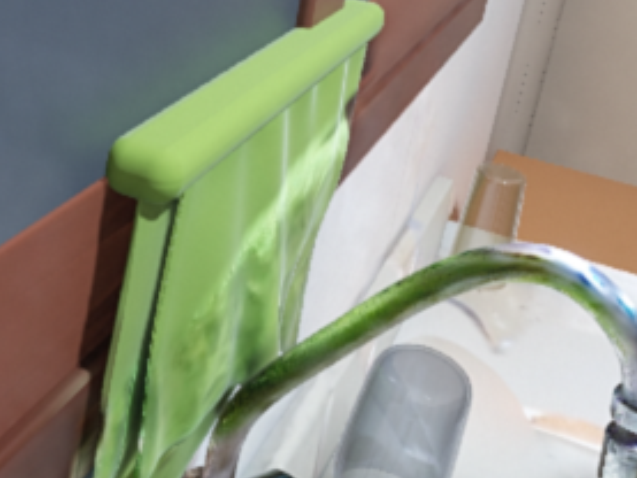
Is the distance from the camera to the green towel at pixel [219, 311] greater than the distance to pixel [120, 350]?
yes
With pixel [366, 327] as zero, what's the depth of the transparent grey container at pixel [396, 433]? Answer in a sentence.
Depth difference is 28.0 centimeters.
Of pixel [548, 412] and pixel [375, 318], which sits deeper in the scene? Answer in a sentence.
Pixel [548, 412] is more distant.
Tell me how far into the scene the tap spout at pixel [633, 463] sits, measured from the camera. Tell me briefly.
Estimated at 44.1 centimeters.
